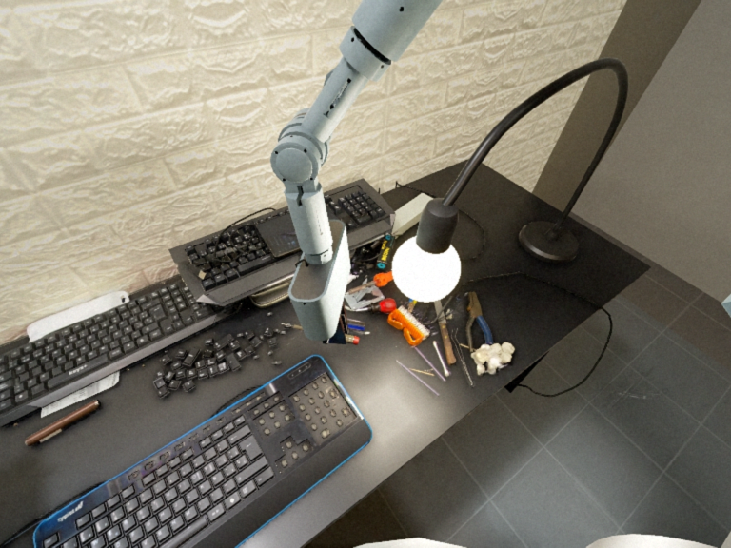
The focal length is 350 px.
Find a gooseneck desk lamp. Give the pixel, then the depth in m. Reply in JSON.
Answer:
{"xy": [415, 271], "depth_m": 0.421}

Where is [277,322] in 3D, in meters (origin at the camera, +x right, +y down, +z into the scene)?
(-0.184, 0.099, 0.709)

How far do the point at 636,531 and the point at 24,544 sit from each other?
5.299ft

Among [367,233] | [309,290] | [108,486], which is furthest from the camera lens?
[367,233]

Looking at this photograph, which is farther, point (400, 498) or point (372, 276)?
point (400, 498)

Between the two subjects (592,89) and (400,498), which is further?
(592,89)

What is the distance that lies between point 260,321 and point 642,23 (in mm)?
1733

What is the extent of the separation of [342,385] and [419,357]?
0.535 feet

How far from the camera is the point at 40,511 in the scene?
1.571 feet

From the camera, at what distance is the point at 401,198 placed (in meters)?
1.005

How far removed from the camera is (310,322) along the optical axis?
0.431m

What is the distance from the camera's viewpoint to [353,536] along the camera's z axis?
1.123m

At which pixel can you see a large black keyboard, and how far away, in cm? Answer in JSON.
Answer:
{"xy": [256, 270], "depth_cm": 69.0}

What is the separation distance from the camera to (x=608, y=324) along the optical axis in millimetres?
1735

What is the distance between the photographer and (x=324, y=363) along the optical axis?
628mm

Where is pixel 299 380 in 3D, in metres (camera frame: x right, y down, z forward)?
(-0.118, 0.186, 0.605)

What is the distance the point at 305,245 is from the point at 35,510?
1.799 feet

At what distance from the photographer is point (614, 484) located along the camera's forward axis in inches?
50.20

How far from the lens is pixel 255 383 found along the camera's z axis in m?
0.621

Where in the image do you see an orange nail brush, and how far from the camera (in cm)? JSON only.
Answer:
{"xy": [419, 333], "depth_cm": 68.4}
